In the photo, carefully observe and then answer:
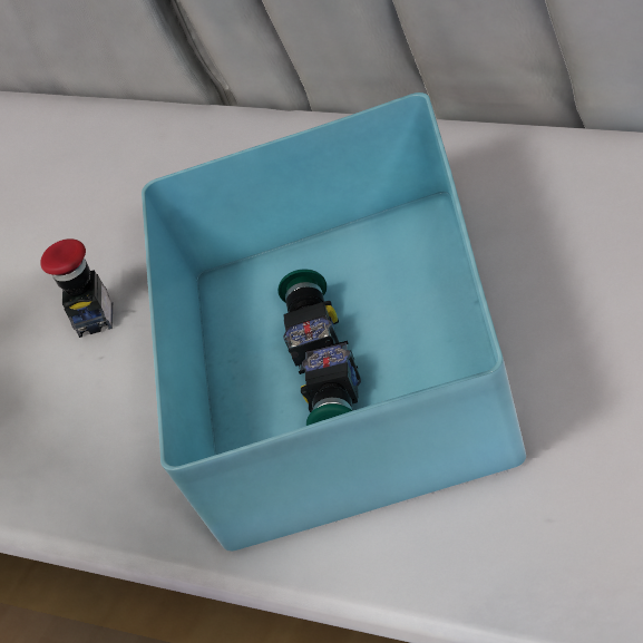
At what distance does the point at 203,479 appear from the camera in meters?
1.282

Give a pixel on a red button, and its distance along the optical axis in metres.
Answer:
(90,293), 1.532 metres

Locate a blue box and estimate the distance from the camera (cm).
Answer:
[217, 285], 155.2 cm

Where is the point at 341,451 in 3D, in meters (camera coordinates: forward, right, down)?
(1.282, 0.013, 0.087)

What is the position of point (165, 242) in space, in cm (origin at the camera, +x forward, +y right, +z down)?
(150.4, -12.2, -6.2)

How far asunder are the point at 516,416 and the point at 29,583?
1241 mm

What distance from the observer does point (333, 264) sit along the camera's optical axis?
152.3 cm

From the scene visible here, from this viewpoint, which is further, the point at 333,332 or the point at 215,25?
the point at 215,25

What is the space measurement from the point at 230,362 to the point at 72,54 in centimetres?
41.3

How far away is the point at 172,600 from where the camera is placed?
7.576ft

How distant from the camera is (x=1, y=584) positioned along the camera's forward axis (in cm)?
241.3

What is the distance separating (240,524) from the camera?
1322 millimetres

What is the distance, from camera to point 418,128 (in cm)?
149.8

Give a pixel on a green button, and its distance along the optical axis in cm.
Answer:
(330,382), 138.9 cm

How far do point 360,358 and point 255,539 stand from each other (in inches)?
6.97

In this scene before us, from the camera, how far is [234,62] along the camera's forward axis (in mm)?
1665

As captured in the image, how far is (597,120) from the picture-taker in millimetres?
1540

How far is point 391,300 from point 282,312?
0.300 ft

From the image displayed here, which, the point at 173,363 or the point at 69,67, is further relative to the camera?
the point at 69,67

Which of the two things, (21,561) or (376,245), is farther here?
(21,561)
